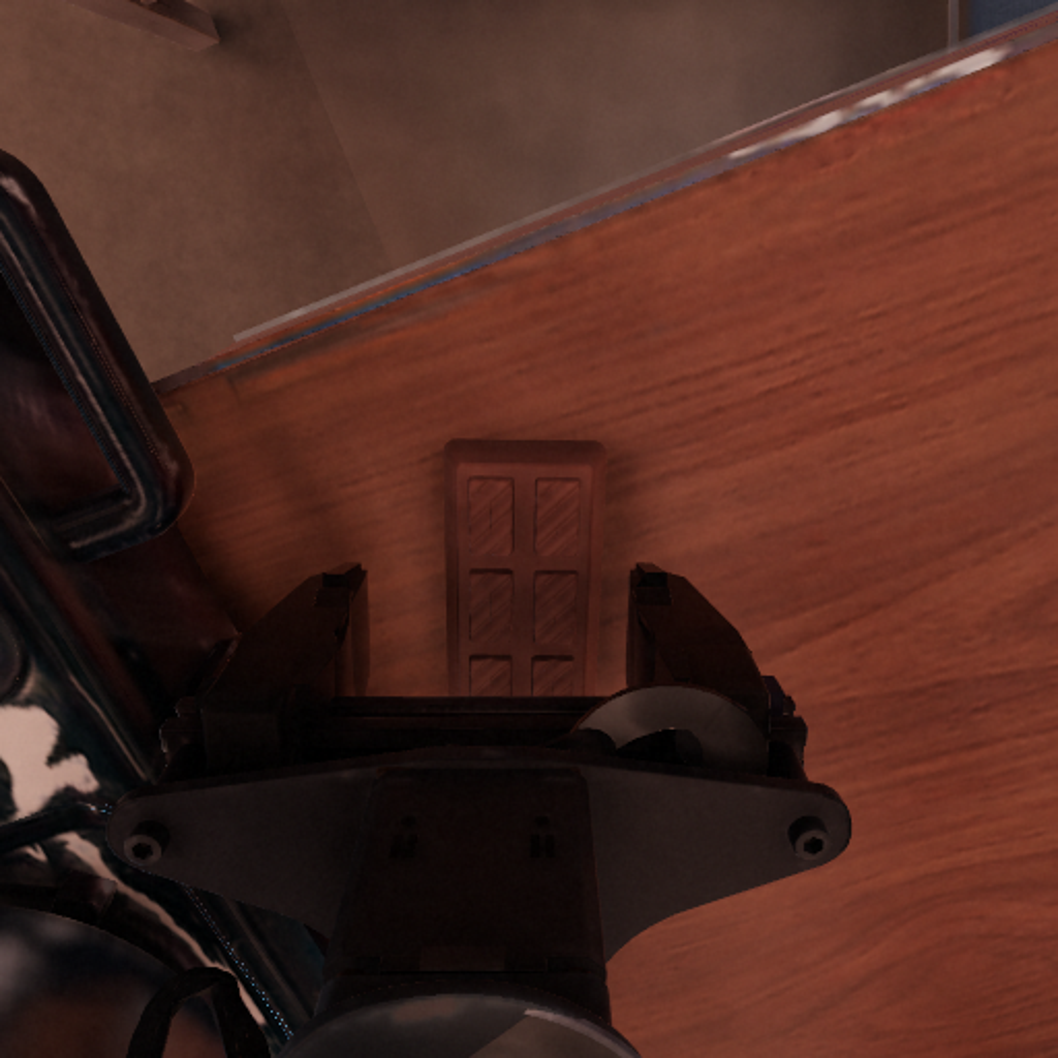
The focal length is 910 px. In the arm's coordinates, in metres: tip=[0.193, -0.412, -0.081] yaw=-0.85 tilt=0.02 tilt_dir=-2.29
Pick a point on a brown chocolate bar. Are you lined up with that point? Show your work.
Brown chocolate bar: pixel (513, 623)
Where the gripper would land: (498, 607)
Gap right in the picture ≈ 0.003 m
Gap up in the picture ≈ -0.004 m
Picture right, in the arm's axes = (cos(yaw), sin(yaw)) = (cos(-0.85), sin(-0.85)) = (0.660, -0.751)
Picture up, in the arm's axes = (-sin(yaw), cos(yaw)) = (0.751, 0.660)
Move = gap right × picture right + gap up × picture up = 0.003 × (0.660, -0.751) + (-0.004) × (0.751, 0.660) = (-0.001, -0.005) m
New position = tip + move = (0.193, -0.412) + (-0.001, -0.005) = (0.192, -0.417) m
Distance to move = √((-0.001)² + (-0.005)²) = 0.005 m
Lined up (within 0.02 m)? 0.005 < 0.02, so yes
